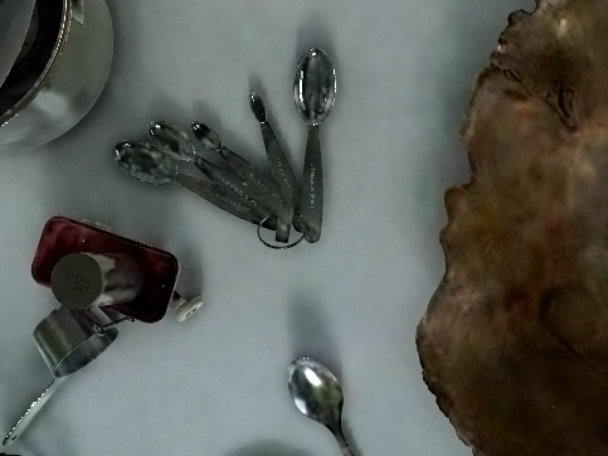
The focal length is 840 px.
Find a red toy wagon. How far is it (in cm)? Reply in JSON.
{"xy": [48, 253], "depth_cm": 57.2}
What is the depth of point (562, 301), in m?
0.531
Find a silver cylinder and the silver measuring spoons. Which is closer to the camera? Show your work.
Silver cylinder: at (96, 285), depth ≈ 48.6 cm
Silver measuring spoons: at (228, 189), depth ≈ 58.0 cm
Depths: 48.6 < 58.0
Closer: silver cylinder
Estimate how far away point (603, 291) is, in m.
0.528
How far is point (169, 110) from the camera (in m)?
0.597
